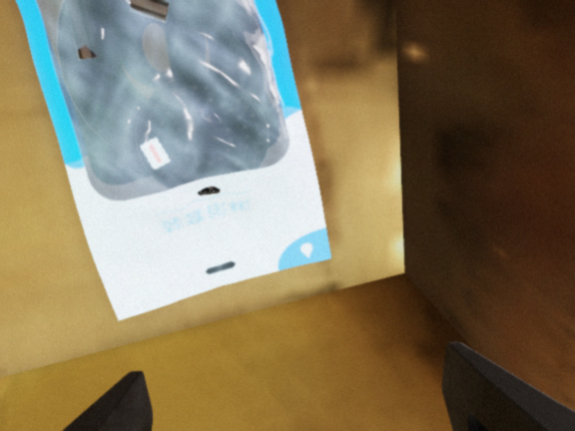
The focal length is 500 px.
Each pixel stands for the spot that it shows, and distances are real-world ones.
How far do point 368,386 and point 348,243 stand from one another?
0.126 metres

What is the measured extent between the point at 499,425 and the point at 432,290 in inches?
13.77

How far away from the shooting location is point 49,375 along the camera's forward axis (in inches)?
15.75

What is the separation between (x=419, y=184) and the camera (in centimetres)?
40.0

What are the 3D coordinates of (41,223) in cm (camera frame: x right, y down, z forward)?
(-17.8, 0.6, 36.0)

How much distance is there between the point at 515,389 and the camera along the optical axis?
8.4 cm

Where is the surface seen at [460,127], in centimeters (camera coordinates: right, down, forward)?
(11.4, -5.8, 33.3)

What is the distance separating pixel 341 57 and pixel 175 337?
26.2cm

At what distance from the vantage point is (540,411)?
7.6 cm

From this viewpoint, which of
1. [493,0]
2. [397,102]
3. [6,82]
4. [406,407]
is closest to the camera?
[493,0]

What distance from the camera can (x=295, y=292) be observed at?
44.6cm

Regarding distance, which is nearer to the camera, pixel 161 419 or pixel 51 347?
pixel 161 419

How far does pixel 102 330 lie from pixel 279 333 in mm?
145

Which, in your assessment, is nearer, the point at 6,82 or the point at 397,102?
the point at 6,82

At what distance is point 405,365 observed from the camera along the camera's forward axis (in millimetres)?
372

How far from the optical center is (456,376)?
0.341 feet

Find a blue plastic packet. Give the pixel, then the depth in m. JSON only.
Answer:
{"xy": [155, 211], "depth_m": 0.333}

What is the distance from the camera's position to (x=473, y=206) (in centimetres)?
34.1
